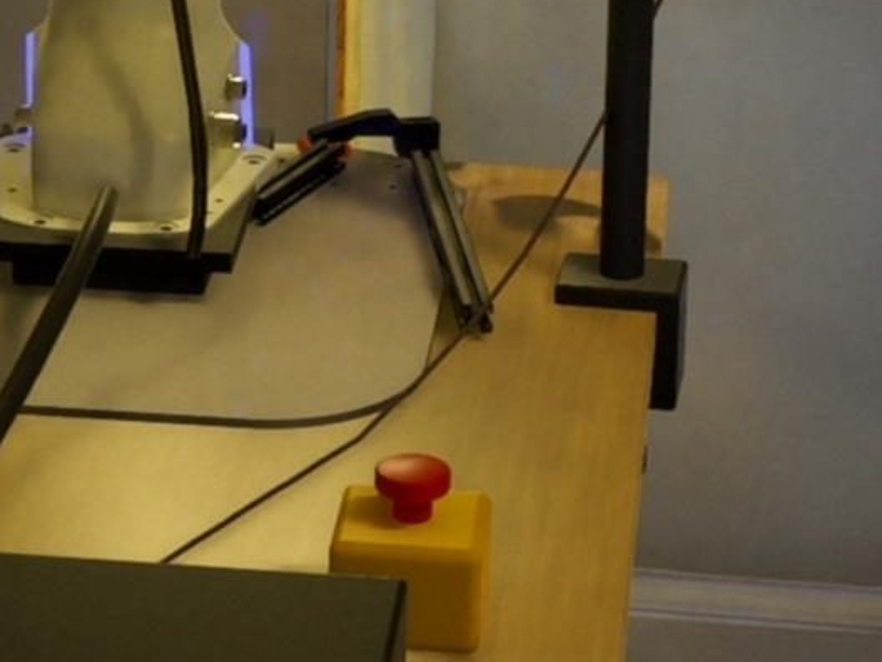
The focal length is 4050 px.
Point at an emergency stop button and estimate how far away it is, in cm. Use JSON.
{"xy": [441, 535], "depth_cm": 211.0}
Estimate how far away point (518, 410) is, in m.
2.407
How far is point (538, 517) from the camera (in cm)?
227.0
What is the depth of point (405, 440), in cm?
236.6
